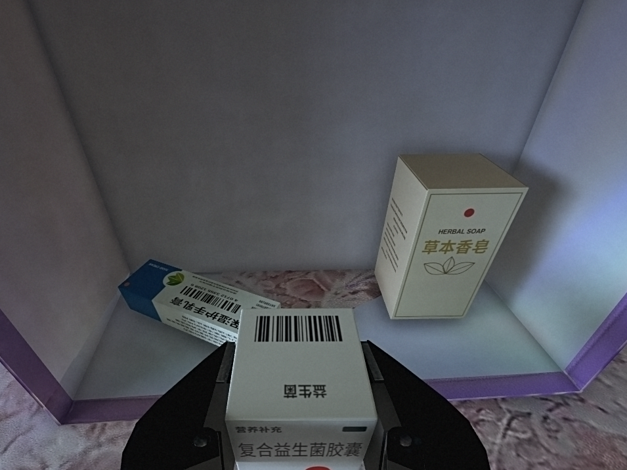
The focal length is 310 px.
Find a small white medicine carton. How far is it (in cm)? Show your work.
Position in the image: (299, 402)
Edges: (227, 404), (374, 403)
Span in pixels = √((374 − 227)² + (404 − 403)²) = 147 px
Actual span ≈ 4.0 cm
Depth = focal length × actual span / span in pixels = 310 × 4.0 / 147 = 8.4 cm
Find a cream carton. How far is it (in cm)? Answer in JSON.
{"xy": [449, 248], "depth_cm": 17.8}
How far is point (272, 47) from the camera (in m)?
0.174
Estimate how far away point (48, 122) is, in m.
0.175
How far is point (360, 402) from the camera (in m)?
0.085
